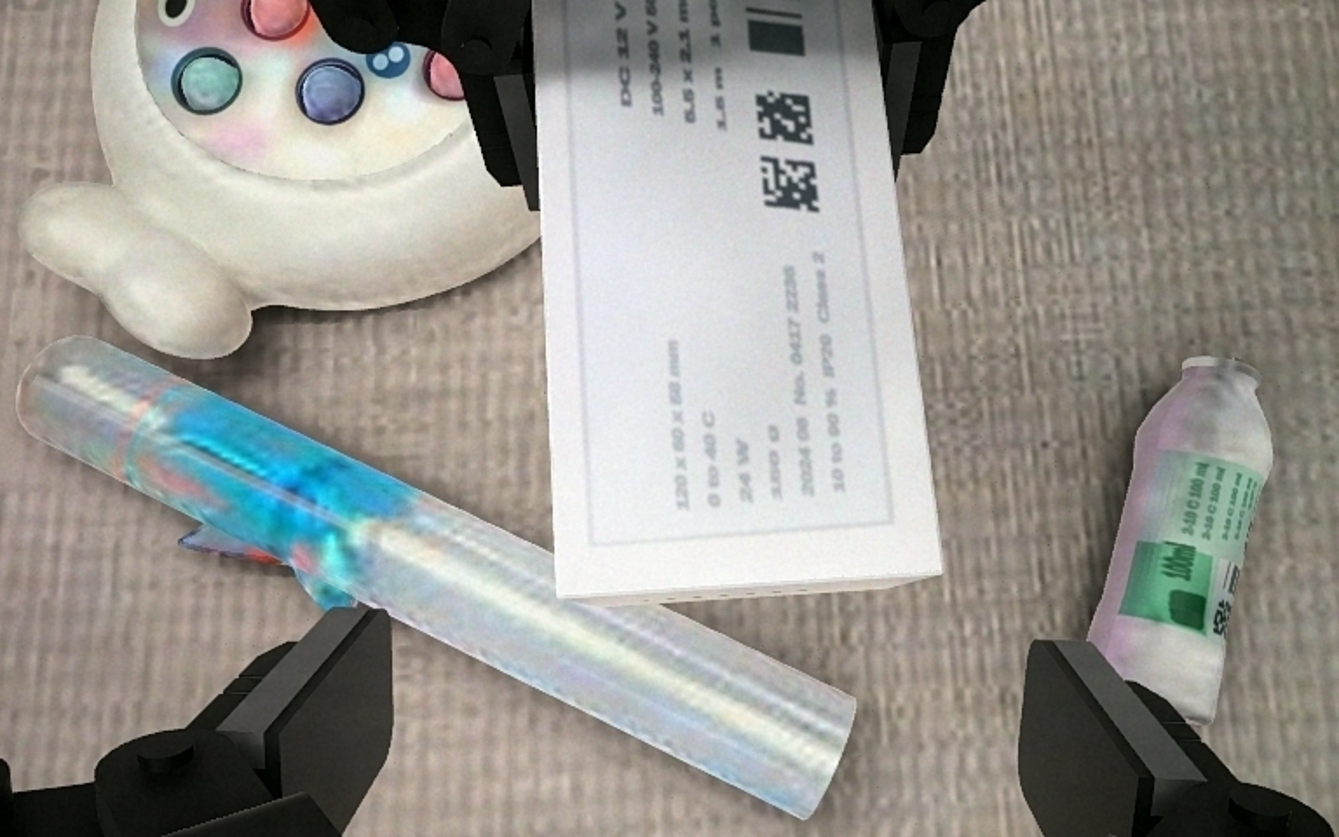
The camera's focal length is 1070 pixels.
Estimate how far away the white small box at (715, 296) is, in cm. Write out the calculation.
Physical size: about 6.1 cm
Endpoints: (544, 304), (908, 289)
Apparent size = sqrt((908 - 544)^2 + (304 - 289)^2) = 364 px
Depth = focal length * physical size / apparent size = 1070 * 6.1 / 364 = 17.9 cm
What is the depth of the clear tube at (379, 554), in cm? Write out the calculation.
Physical size: about 30.2 cm
Endpoints: (18, 385), (834, 769)
Apparent size = sqrt((834 - 18)^2 + (769 - 385)^2) = 902 px
Depth = focal length * physical size / apparent size = 1070 * 30.2 / 902 = 35.8 cm
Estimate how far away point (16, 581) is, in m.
0.398
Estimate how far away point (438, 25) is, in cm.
18.2
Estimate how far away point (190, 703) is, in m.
0.386
